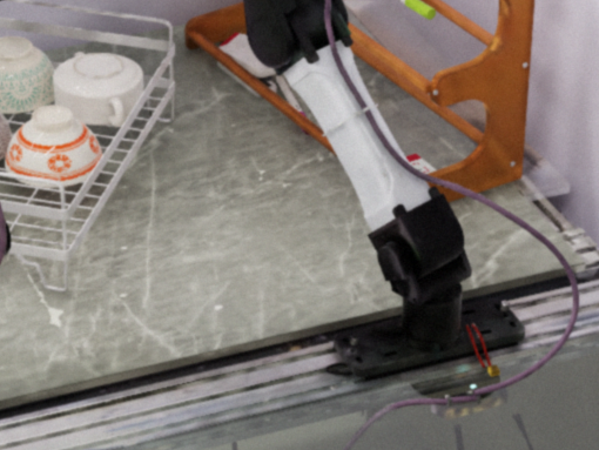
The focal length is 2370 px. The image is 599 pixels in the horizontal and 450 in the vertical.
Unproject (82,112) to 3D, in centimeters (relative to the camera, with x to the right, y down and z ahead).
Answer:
(-26.0, -13.5, 283.7)

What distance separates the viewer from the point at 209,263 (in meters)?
2.683

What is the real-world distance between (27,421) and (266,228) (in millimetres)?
436

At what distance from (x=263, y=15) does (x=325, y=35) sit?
0.074m

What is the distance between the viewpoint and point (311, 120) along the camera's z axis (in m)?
2.956

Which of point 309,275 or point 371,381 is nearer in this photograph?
point 371,381

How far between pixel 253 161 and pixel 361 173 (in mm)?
406

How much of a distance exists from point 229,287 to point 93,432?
0.299 meters

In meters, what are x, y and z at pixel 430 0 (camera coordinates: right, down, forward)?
(0.159, -0.273, 2.878)

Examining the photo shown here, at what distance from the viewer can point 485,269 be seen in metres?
2.678

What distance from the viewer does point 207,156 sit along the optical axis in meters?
2.879

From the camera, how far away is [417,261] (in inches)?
96.84

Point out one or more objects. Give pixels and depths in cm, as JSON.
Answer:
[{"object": "white wire dish rack", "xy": [25, 250], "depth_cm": 260.7}]

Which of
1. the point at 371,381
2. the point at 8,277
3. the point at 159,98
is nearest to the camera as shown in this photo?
the point at 371,381

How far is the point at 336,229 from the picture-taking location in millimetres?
2745

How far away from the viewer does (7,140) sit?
9.133 feet

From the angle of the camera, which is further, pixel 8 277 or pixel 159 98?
pixel 159 98

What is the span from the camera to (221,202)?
2.792 m
